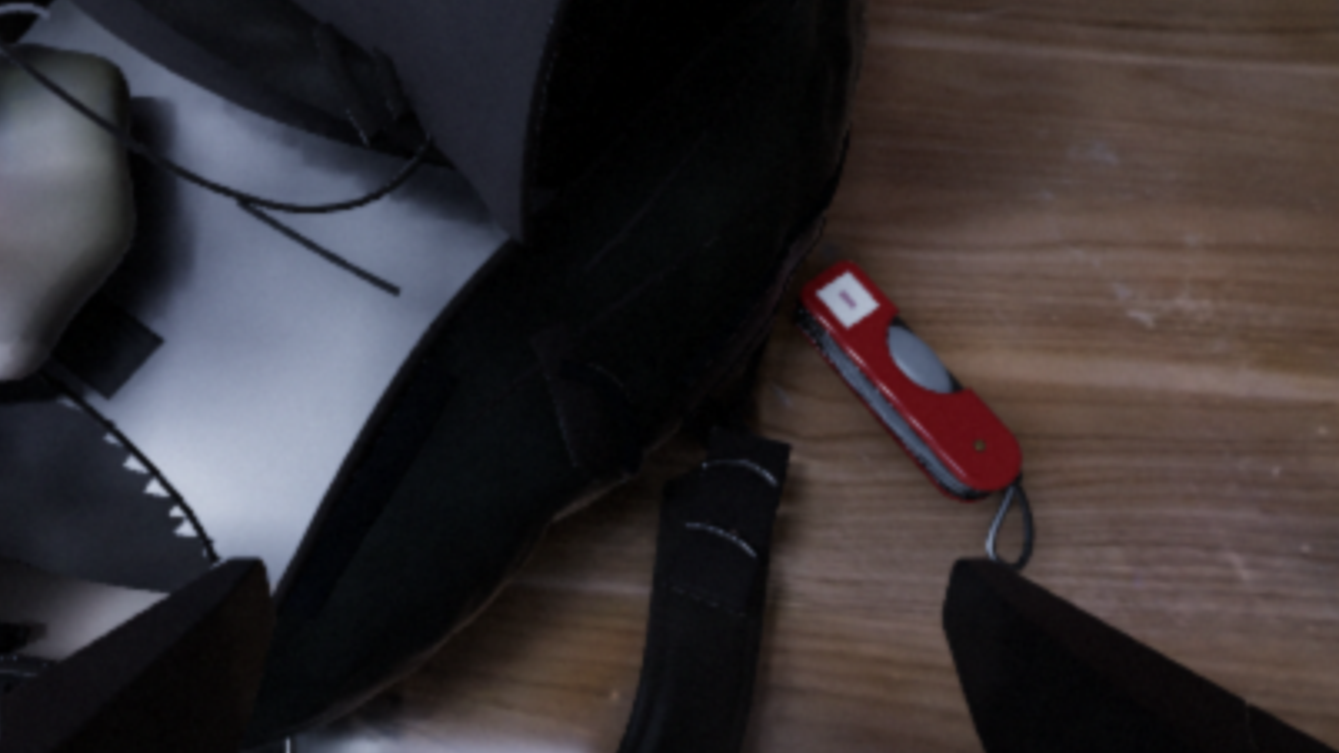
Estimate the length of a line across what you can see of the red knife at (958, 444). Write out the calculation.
True size ≈ 13.8 cm
Edge pixels: (817, 276), (1035, 536)
Size in pixels = √((1035 - 817)² + (536 - 276)²) = 339 px
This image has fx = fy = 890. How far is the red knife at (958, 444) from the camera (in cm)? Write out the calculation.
Depth = focal length · true size / size in pixels = 890 · 13.8 / 339 = 36.2 cm
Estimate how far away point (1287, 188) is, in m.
0.415
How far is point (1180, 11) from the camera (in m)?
0.447
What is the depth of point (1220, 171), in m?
0.417
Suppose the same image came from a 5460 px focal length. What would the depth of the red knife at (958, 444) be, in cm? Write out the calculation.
Depth = focal length · true size / size in pixels = 5460 · 13.8 / 339 = 222.3 cm
